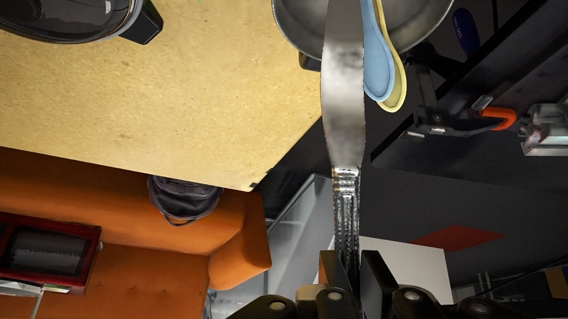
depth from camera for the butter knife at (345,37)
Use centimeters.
19.0
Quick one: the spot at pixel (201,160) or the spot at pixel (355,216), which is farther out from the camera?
spot at pixel (201,160)
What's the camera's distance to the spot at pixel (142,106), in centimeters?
44.9
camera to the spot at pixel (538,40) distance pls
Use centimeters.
34.4
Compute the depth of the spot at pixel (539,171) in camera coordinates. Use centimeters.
57.7
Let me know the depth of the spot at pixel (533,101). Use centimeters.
40.2
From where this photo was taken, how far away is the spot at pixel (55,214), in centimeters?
167.6
